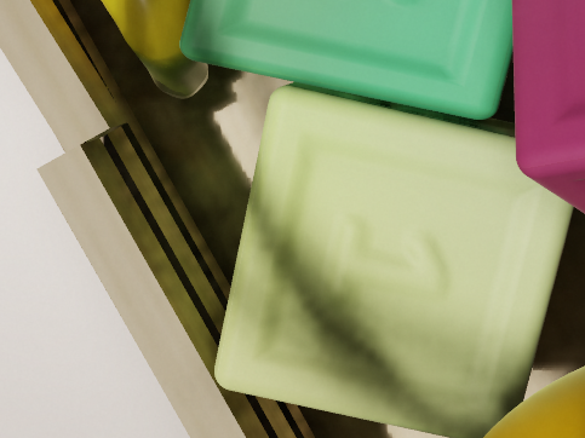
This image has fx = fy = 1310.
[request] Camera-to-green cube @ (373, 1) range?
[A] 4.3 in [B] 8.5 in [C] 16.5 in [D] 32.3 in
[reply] B
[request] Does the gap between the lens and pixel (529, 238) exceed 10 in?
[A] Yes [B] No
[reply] B
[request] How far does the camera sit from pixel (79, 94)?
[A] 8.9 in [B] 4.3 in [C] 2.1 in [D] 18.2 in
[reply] A
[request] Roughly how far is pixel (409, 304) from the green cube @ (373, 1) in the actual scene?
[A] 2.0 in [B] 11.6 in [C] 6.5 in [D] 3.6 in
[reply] A
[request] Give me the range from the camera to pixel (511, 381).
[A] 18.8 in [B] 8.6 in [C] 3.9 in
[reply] B
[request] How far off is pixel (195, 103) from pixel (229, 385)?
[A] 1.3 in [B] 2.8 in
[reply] B
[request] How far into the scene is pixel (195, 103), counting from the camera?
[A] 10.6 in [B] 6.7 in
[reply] A
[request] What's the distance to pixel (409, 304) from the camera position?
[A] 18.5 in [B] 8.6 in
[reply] B
